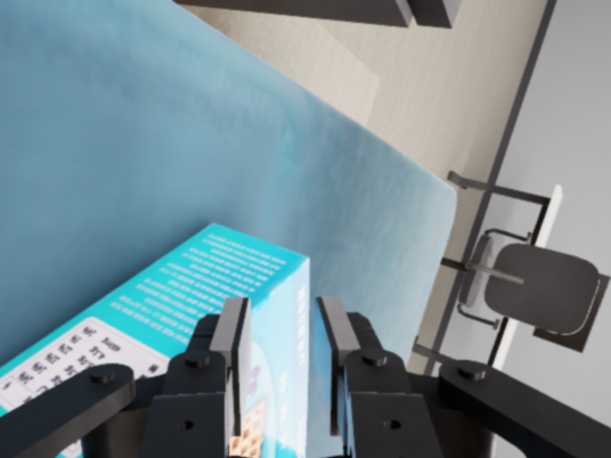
Measured only along the gripper's pointing direction, how far away from the fingertips is the point at (41,158)?
a) 3.1 centimetres
b) 1.6 centimetres
Answer: a
Measured only along the gripper's pointing direction, how far away from the fingertips is the point at (75,177)?
a) 1.4 centimetres
b) 4.3 centimetres
c) 2.4 centimetres
d) 7.6 centimetres
Answer: b
Which way must you shift to be aligned with the point at (41,158): left or right?
a) left
b) right
Answer: a
what's the in-plane offset to the point at (75,177) from the tool tip's line
a) left by 7.1 centimetres, then up by 4.0 centimetres
b) right by 7.1 centimetres, then down by 4.0 centimetres
c) right by 7.1 centimetres, then up by 4.0 centimetres
d) left by 7.1 centimetres, then down by 4.0 centimetres
Answer: a
Need the vertical delta between the gripper's pointing axis and the point at (41,158) in end-effector coordinates.
a) down by 4.7 centimetres
b) up by 4.7 centimetres
Answer: b
